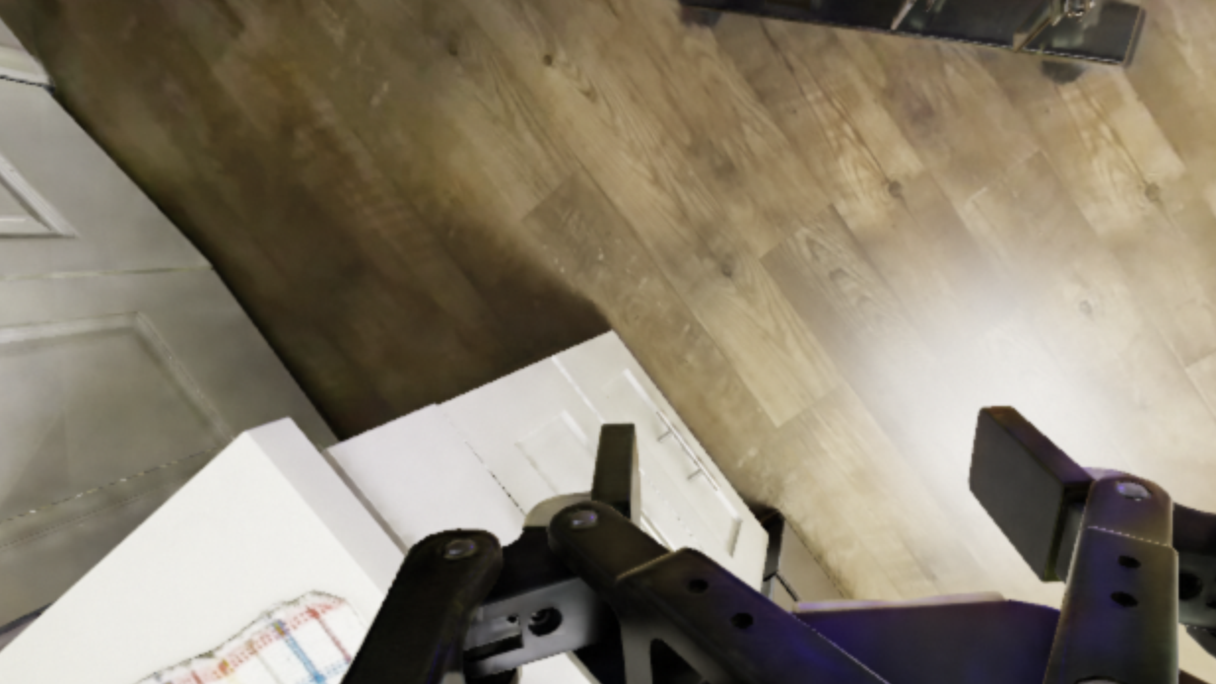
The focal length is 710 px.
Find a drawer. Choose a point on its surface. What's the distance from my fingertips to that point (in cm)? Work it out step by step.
Where the fingertips would meet: pixel (800, 435), depth: about 17.0 cm
Drawer: pixel (732, 519), depth: about 116.4 cm
Ahead = object depth - fingertip depth = 116.4 - 17.0 = 99.4 cm
Right of the fingertips: about 3.2 cm
Down from the fingertips: about 14.7 cm
Distance = sqrt(ahead^2 + right^2 + down^2) = sqrt(99.4^2 + 3.2^2 + 14.7^2) = 100.5 cm
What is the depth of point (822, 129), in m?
1.173
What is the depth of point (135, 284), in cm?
121.6
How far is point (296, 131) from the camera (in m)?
1.319
